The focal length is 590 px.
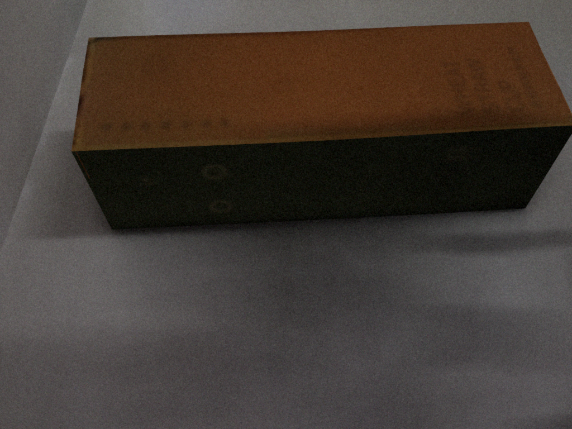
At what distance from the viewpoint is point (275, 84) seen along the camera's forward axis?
10.03 inches

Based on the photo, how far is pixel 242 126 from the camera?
242mm

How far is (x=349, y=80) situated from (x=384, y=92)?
0.016 meters

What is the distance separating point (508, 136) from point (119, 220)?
0.181 metres

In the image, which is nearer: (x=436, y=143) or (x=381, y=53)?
(x=436, y=143)

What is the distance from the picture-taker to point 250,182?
260 mm

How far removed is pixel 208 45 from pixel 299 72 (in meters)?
0.045

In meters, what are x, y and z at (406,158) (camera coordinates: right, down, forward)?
(0.052, -0.024, 0.253)

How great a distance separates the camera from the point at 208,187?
0.861 feet

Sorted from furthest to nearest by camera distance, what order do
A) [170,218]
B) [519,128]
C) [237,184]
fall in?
[170,218], [237,184], [519,128]

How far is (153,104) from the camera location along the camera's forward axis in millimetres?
248

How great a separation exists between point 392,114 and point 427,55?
4.0 cm

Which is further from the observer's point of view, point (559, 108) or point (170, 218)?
point (170, 218)

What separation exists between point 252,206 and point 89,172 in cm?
7.5

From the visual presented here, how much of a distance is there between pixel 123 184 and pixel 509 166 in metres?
0.172

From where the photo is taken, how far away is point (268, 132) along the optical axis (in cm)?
24.0

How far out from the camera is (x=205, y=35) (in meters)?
0.272

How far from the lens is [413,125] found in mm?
242

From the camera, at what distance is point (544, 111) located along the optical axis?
9.65 inches

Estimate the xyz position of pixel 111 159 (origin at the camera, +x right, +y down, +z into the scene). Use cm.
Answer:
(-7.2, -2.3, 24.1)

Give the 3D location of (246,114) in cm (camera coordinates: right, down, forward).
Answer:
(-1.7, -4.2, 24.5)

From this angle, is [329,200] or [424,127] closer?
[424,127]

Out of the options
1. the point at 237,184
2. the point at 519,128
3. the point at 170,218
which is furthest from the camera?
the point at 170,218
